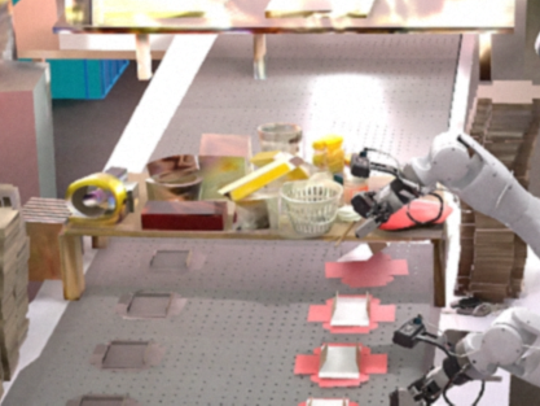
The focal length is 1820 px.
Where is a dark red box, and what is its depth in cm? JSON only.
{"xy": [178, 214], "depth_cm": 405.0}
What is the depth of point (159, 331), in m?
3.994
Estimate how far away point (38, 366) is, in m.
3.852
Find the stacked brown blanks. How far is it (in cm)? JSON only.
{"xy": [500, 118], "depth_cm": 388.2}
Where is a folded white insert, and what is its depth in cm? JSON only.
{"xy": [361, 314], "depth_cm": 403.1}
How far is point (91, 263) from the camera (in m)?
4.343
